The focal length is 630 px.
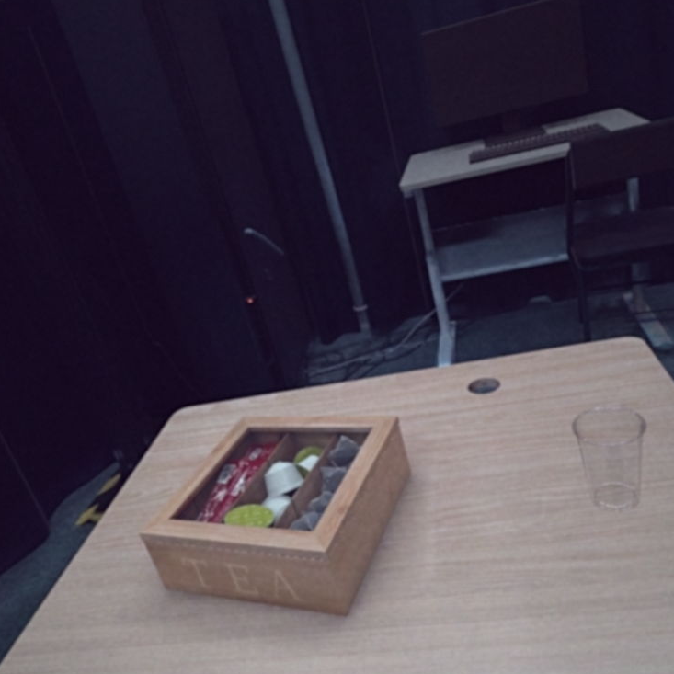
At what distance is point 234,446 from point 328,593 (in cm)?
26.0

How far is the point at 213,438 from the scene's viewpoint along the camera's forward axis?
1.01 metres

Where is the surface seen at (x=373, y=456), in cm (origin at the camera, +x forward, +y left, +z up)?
(70.1, -4.1, -13.4)

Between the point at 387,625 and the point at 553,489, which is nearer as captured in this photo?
the point at 387,625

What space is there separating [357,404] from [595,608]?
1.655 ft

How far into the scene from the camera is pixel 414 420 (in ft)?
2.99

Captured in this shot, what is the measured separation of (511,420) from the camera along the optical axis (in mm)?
848

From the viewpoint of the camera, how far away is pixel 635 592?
557mm

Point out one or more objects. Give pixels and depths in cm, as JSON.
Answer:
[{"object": "clear plastic cup", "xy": [611, 445], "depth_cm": 60.4}, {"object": "light wooden tea box", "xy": [331, 503], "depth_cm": 64.4}]

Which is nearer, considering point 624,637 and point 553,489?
point 624,637

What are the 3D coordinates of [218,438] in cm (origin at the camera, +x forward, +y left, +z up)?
(101.1, 19.1, -16.3)

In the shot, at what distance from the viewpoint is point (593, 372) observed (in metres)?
0.91

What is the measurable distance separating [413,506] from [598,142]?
53.51 inches

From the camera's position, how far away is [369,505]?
0.68 m

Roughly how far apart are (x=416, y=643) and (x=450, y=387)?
0.46 metres

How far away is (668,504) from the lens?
642 mm

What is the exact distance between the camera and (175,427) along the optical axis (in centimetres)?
108.5
